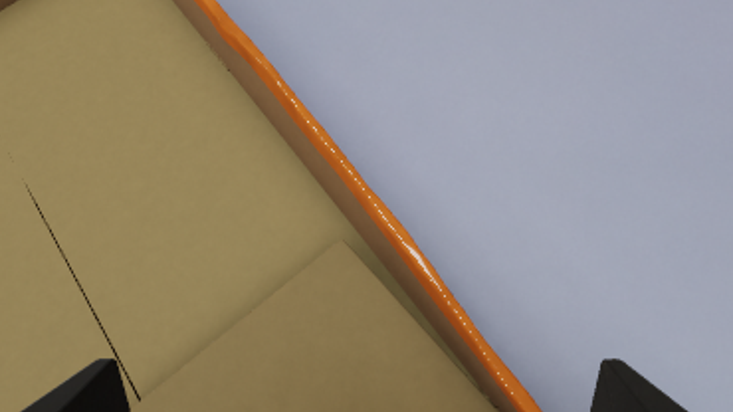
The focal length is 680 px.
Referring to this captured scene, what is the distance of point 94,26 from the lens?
0.401m

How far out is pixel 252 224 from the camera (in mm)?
328

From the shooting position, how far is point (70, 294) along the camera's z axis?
32.8 centimetres

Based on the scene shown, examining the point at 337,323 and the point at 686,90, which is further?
the point at 686,90

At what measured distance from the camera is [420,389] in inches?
10.69

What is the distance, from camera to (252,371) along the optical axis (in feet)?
0.939

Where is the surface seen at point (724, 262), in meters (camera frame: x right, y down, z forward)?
(0.153, 0.024, 0.287)

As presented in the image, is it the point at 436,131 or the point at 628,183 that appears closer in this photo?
the point at 628,183

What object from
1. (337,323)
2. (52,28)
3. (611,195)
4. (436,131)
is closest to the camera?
(337,323)

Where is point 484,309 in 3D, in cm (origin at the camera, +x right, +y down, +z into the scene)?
(5.2, 4.5, 29.5)

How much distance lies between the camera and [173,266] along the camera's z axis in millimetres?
326

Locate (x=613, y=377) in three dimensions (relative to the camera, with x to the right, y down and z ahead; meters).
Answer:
(0.039, 0.027, 0.105)

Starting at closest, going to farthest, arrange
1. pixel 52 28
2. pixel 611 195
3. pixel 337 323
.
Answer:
pixel 337 323 < pixel 611 195 < pixel 52 28

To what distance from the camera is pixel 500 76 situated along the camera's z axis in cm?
34.6

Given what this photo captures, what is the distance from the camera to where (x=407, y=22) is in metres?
0.372

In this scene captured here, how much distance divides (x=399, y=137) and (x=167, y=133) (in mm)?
123

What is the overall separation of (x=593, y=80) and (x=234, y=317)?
20.9 centimetres

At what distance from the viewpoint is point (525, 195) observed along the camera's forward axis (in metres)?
0.315

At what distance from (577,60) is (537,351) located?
0.499 feet

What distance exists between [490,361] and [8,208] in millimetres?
259

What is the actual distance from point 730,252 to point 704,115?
70 millimetres

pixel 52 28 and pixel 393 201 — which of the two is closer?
pixel 393 201

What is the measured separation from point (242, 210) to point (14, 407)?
0.133m
